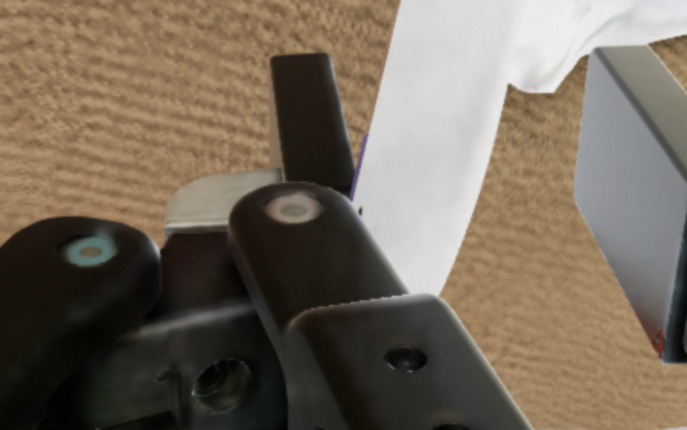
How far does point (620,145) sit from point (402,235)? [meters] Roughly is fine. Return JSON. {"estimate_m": 0.03}
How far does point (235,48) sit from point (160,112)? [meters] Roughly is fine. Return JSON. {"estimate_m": 0.02}
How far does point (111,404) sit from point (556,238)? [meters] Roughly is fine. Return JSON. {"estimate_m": 0.24}
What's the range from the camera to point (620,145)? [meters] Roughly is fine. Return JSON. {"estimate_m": 0.16}
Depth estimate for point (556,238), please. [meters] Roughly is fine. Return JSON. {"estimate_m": 0.35}
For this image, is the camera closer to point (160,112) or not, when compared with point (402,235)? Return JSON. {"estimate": false}
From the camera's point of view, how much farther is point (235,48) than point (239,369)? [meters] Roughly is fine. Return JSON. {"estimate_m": 0.16}
